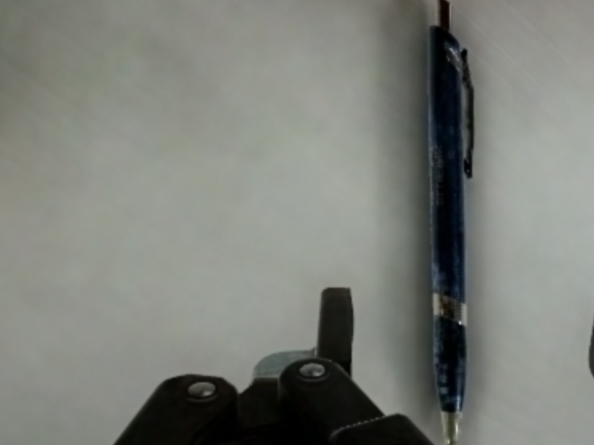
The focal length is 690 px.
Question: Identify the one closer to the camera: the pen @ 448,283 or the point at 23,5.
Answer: I'd say the pen @ 448,283.

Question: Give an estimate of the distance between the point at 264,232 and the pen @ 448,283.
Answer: Approximately 6.1 cm.

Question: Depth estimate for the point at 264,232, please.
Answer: Close to 22.3 cm.

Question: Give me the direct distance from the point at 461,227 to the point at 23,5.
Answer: Best guess: 16.2 cm.

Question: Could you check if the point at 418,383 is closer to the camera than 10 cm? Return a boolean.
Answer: False

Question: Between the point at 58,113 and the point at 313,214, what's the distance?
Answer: approx 9.0 cm

